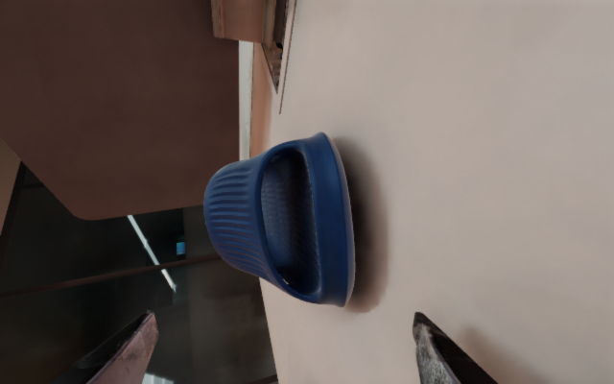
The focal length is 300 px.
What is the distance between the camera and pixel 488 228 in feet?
0.29

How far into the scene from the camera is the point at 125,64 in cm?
37.1

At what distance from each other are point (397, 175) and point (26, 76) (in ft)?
1.47

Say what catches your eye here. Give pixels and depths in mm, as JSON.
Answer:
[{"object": "blue slipper", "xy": [293, 242], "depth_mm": 256}]

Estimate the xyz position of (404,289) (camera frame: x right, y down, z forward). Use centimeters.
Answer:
(4.4, 4.4, 13.4)

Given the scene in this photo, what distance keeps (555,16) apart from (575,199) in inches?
1.57

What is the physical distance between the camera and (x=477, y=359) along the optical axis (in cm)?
9.8

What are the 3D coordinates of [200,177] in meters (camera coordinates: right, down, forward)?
(-0.211, -0.030, 0.597)

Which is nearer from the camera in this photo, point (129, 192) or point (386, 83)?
point (386, 83)

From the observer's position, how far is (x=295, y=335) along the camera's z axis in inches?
15.30

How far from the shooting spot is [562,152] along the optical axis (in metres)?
0.07

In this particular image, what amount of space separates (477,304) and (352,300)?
105 millimetres

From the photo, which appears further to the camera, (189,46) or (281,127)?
(189,46)

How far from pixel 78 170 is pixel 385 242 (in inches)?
21.43

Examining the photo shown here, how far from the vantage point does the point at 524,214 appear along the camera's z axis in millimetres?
77

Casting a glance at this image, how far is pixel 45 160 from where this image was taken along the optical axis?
0.46 meters

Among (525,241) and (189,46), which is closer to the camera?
(525,241)

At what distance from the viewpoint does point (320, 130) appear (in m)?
0.21
